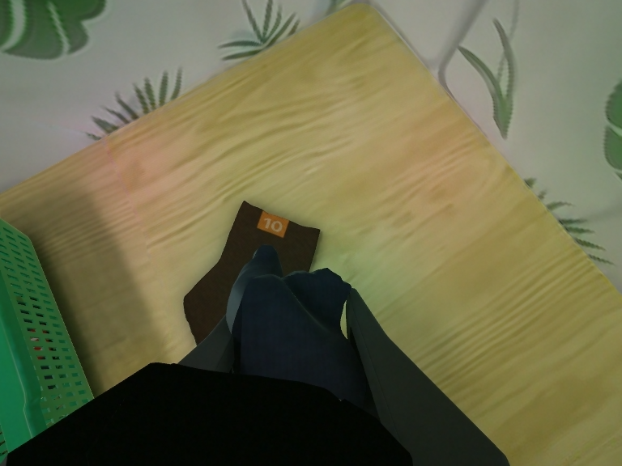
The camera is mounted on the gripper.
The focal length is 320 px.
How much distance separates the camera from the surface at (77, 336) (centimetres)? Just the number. 28.4
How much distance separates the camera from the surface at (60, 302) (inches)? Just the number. 11.5
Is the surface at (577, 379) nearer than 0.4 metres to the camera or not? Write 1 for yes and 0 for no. 1
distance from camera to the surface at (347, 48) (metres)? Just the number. 0.357
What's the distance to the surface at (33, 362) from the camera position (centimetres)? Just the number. 21.5
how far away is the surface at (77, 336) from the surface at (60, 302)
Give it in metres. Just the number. 0.037
